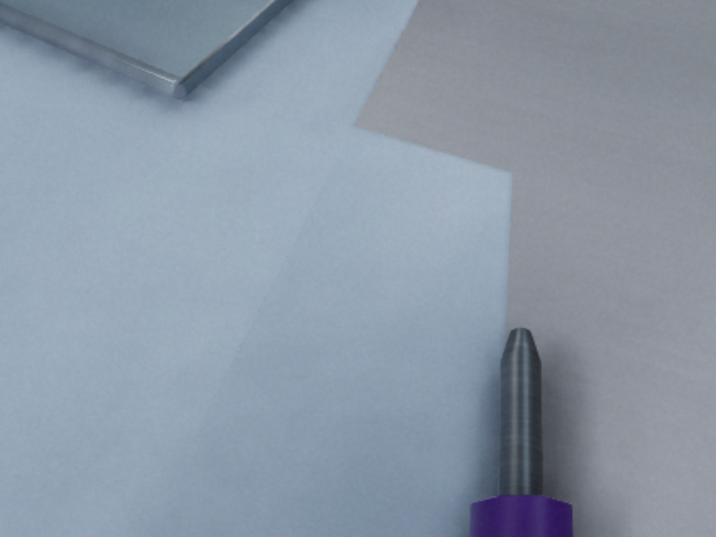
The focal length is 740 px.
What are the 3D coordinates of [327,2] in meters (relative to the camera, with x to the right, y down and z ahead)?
(-0.006, -0.066, 0.192)

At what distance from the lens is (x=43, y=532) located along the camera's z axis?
131 mm

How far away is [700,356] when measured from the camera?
0.124 metres

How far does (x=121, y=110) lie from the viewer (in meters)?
0.181

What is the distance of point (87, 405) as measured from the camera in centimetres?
14.2

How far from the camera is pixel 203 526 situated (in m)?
0.126

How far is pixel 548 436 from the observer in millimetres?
122

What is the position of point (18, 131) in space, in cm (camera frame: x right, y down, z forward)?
(-7.2, -3.0, 18.3)

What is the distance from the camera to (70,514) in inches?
5.17

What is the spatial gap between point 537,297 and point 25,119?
4.79 inches

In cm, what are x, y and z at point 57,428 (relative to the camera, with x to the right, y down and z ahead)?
(-5.0, 2.8, 14.0)

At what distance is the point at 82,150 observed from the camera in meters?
0.176

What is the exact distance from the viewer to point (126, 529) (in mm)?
128

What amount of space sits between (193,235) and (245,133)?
0.028m
